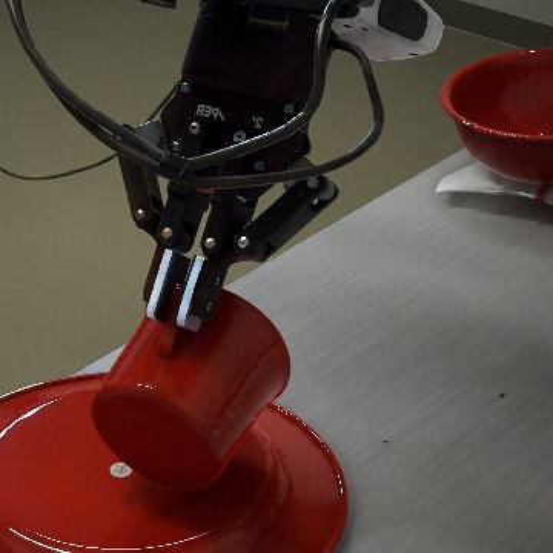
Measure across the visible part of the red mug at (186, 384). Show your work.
True size ~ 11.2 cm
Endpoints: (126, 463), (249, 302)
Size in pixels = sqrt((249 - 126)**2 + (463 - 302)**2) = 203 px
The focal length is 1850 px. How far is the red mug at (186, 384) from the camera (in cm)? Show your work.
Distance from the camera = focal length * true size / size in pixels = 1850 * 11.2 / 203 = 102.1 cm
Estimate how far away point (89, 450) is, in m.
1.072
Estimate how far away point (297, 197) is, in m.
0.961
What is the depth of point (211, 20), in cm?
97.4
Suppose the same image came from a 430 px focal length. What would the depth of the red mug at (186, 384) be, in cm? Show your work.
Distance from the camera = focal length * true size / size in pixels = 430 * 11.2 / 203 = 23.7 cm
